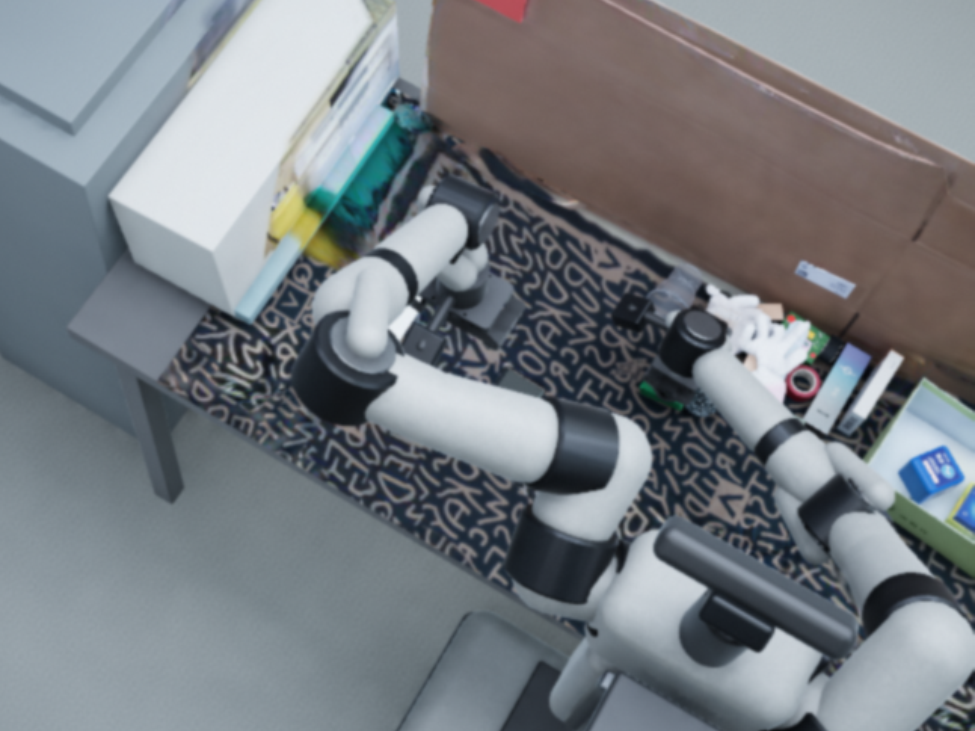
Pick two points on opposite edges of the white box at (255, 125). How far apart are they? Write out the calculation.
Physical span ≈ 25.6 cm
Edge pixels: (196, 83), (345, 188)
Span in pixels = √((345 - 196)² + (188 - 83)²) = 182 px
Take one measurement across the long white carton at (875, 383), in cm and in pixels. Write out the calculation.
Physical span ≈ 12.6 cm
Edge pixels: (844, 433), (896, 352)
Span in pixels = √((896 - 844)² + (433 - 352)²) = 96 px
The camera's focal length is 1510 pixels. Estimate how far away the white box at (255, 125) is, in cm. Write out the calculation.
Depth = focal length · physical span / span in pixels = 1510 · 25.6 / 182 = 212.4 cm
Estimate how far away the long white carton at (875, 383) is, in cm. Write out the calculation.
Depth = focal length · physical span / span in pixels = 1510 · 12.6 / 96 = 198.2 cm
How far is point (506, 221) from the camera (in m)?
2.128
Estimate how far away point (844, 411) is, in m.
2.040
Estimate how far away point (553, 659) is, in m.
2.429
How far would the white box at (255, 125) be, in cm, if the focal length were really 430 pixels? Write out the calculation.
Depth = focal length · physical span / span in pixels = 430 · 25.6 / 182 = 60.5 cm
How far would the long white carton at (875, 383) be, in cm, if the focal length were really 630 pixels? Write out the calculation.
Depth = focal length · physical span / span in pixels = 630 · 12.6 / 96 = 82.7 cm
